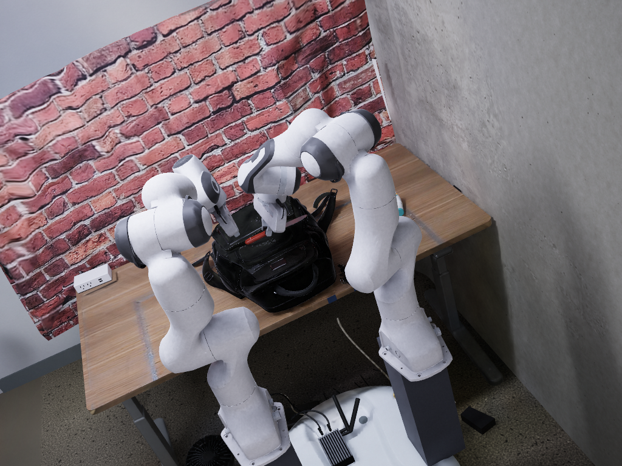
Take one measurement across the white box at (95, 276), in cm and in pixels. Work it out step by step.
Actual size ≈ 15.5 cm
Edge pixels: (73, 286), (111, 270)
Size in pixels = √((111 − 73)² + (286 − 270)²) = 41 px
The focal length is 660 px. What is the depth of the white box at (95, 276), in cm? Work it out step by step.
Depth = focal length × actual size ÷ size in pixels = 660 × 15.5 ÷ 41 = 249.5 cm
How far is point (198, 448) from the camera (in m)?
2.849
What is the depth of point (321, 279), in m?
2.148
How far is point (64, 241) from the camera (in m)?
2.550
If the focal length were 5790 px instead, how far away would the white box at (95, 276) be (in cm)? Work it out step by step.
Depth = focal length × actual size ÷ size in pixels = 5790 × 15.5 ÷ 41 = 2188.9 cm
